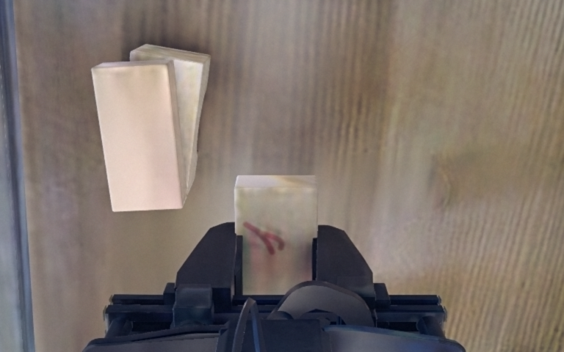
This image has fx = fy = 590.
Question: I want to know how far the spot at pixel (482, 212) is from the camera. Give it in m. Number only.
Answer: 0.291

Question: The spot at pixel (545, 144): less than 0.4 m from camera? True or false?
Answer: true

Question: Determine whether the flat block @ (131, 92) or the spot at pixel (418, 195) is closer to the camera.
Answer: flat block @ (131, 92)

Question: Which is nearer in depth, the spot at pixel (468, 256) or the spot at pixel (189, 101)?
Answer: spot at pixel (189, 101)

Question: In this photo, does the spot at pixel (366, 109) lie less than 0.2 m from the point the shot was taken from? True or false?
Answer: false

Question: Depth of the spot at pixel (258, 26) from the viewer? Give it in m. Number only.
Answer: 0.262

Question: How far is it from the spot at pixel (545, 144) over to the flat block @ (131, 92)? Give it in m. Number only.
Answer: 0.191

